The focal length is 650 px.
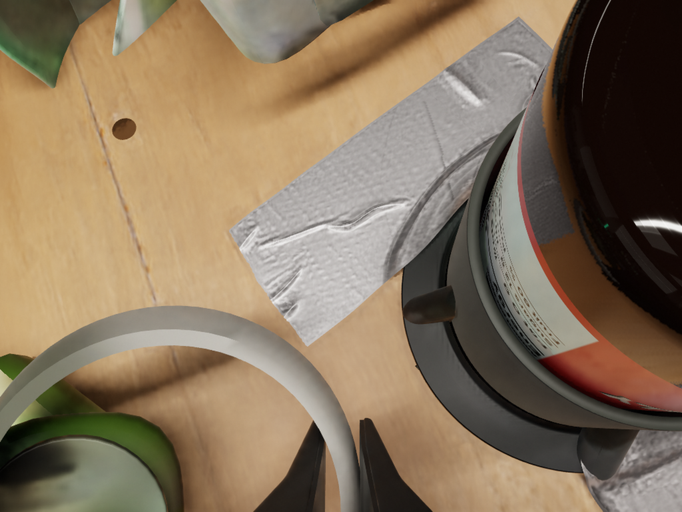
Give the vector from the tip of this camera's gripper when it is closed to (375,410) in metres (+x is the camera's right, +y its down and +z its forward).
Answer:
(0.010, 0.002, 0.039)

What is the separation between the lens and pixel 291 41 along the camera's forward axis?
0.603ft

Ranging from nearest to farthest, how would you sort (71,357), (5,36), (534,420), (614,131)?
(614,131), (71,357), (534,420), (5,36)

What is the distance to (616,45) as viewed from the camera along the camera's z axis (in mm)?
76

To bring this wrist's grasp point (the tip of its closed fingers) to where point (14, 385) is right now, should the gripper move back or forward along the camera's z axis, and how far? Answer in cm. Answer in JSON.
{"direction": "back", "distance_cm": 2.2}

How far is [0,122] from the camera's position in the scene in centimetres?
23.6

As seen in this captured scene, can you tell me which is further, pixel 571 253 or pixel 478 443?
pixel 478 443

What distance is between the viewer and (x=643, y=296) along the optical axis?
0.243 ft

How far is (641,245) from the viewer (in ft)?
0.236

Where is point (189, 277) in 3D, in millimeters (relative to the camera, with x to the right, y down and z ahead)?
(-51, 7, 217)

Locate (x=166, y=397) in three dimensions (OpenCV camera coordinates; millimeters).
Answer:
(-56, 45, 208)

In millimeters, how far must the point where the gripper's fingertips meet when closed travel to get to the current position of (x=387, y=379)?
44

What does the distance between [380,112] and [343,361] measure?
0.280ft

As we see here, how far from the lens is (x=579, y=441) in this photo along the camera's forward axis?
0.614 ft

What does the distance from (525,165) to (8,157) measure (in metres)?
0.201

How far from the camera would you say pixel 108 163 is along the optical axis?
22.9 centimetres

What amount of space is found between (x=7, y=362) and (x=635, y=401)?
0.172 meters

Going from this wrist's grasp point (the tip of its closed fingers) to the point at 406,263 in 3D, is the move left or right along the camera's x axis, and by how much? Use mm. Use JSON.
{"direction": "right", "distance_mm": 20}

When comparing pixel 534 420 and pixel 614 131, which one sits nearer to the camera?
pixel 614 131

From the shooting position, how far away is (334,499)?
0.646 ft

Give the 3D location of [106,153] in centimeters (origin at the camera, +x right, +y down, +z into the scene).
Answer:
(-8.3, -3.6, 23.0)

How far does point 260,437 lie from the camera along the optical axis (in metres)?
0.203

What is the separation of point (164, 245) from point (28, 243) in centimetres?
4.8

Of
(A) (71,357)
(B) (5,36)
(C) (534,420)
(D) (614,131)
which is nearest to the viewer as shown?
(D) (614,131)

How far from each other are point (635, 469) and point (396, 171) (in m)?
0.116

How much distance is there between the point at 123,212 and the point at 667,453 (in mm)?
188

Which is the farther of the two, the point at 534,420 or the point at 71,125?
the point at 71,125
